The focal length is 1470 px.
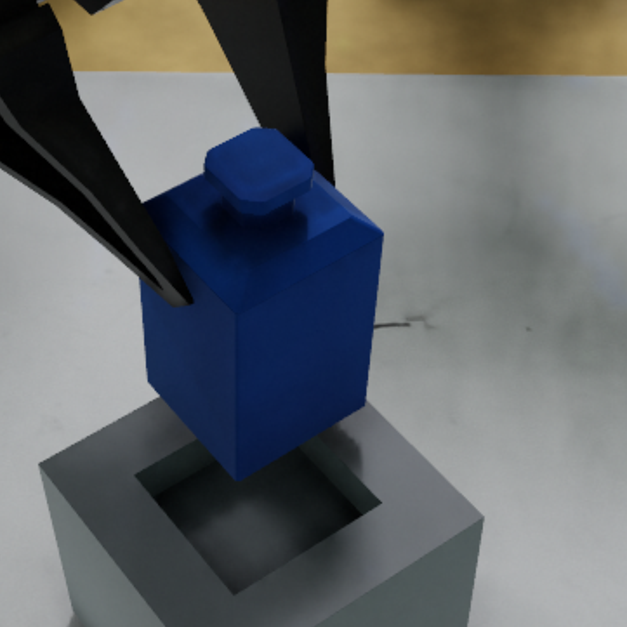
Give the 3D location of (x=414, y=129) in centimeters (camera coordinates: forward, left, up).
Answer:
(64.4, -4.3, 7.9)

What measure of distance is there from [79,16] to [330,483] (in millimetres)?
389

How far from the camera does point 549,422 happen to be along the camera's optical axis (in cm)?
53.3

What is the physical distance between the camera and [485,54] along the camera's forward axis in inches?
28.37

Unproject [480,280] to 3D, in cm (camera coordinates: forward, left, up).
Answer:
(58.2, -6.5, 1.3)

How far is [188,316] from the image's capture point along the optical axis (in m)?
0.374

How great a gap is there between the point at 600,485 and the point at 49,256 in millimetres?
235

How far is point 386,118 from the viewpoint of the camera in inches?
25.53

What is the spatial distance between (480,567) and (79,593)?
0.439 ft

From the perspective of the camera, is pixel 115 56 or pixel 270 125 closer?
pixel 270 125

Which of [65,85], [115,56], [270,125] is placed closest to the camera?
[65,85]

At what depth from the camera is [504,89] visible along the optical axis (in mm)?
661

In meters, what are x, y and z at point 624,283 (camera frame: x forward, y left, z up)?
(0.580, -0.120, 0.011)

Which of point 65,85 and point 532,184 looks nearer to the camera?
point 65,85

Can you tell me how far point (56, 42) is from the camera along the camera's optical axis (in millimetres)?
329

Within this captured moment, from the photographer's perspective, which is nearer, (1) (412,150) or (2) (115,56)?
(1) (412,150)

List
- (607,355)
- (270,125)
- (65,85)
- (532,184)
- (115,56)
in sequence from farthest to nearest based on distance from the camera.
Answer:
(115,56) > (532,184) > (607,355) > (270,125) > (65,85)

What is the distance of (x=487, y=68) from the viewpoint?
71.3 cm

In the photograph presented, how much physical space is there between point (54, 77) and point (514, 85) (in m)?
0.363

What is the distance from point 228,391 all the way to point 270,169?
0.059 m

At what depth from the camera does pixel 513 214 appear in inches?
23.91

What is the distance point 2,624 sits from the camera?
475 mm

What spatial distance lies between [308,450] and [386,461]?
2.8cm
